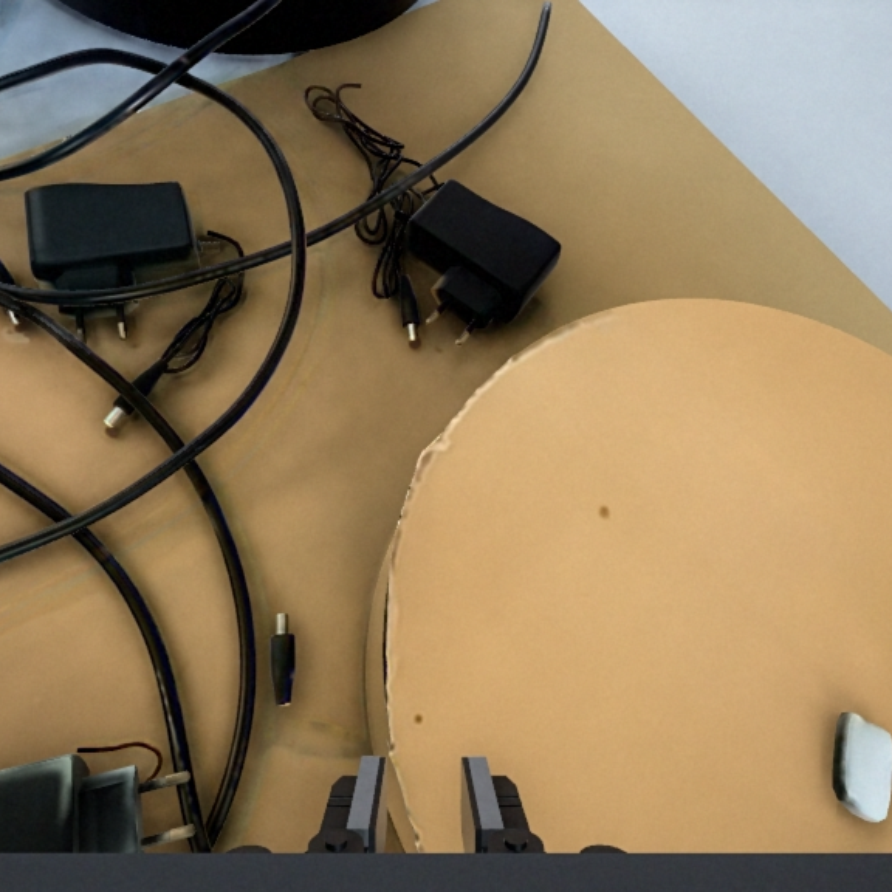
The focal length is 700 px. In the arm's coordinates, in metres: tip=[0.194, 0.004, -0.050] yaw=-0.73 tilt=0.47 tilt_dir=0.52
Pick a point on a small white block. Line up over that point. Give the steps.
Small white block: at (860, 747)
Where the gripper would land: (406, 794)
Gap right in the picture ≈ 0.157 m
Gap up in the picture ≈ 0.014 m
Picture right, in the arm's axes = (cos(yaw), sin(yaw)) = (cos(-0.73), sin(-0.73)) = (0.745, -0.667)
Picture up, in the arm's axes = (-sin(yaw), cos(yaw)) = (0.667, 0.745)
Move = gap right * picture right + gap up * picture up = 0.157 * (0.745, -0.667) + 0.014 * (0.667, 0.745) = (0.126, -0.094) m
Target = tip + move = (0.194, 0.004) + (0.126, -0.094) = (0.320, -0.090) m
Distance to move = sqrt(0.126^2 + (-0.094)^2) = 0.157 m
Lined up already (within 0.02 m)? 0.157 >= 0.02, so no
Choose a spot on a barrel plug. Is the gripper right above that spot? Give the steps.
Barrel plug: at (281, 680)
Where the gripper would land: (406, 794)
Gap right in the picture ≈ -0.043 m
Gap up in the picture ≈ 0.038 m
Picture right, in the arm's axes = (cos(yaw), sin(yaw)) = (cos(-0.73), sin(-0.73)) = (0.745, -0.667)
Picture up, in the arm's axes = (-sin(yaw), cos(yaw)) = (0.667, 0.745)
Move = gap right * picture right + gap up * picture up = -0.043 * (0.745, -0.667) + 0.038 * (0.667, 0.745) = (-0.007, 0.057) m
Target = tip + move = (0.194, 0.004) + (-0.007, 0.057) = (0.187, 0.061) m
Distance to move = sqrt((-0.007)^2 + 0.057^2) = 0.057 m
Lined up (within 0.02 m)? 0.057 >= 0.02, so no
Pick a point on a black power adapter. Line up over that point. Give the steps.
Black power adapter: at (476, 288)
Where the gripper would land: (406, 794)
Gap right in the picture ≈ 0.043 m
Gap up in the picture ≈ 0.233 m
Picture right, in the arm's axes = (cos(yaw), sin(yaw)) = (cos(-0.73), sin(-0.73)) = (0.745, -0.667)
Picture up, in the arm's axes = (-sin(yaw), cos(yaw)) = (0.667, 0.745)
Move = gap right * picture right + gap up * picture up = 0.043 * (0.745, -0.667) + 0.233 * (0.667, 0.745) = (0.187, 0.145) m
Target = tip + move = (0.194, 0.004) + (0.187, 0.145) = (0.381, 0.149) m
Distance to move = sqrt(0.187^2 + 0.145^2) = 0.237 m
Lined up already (within 0.02 m)? 0.237 >= 0.02, so no
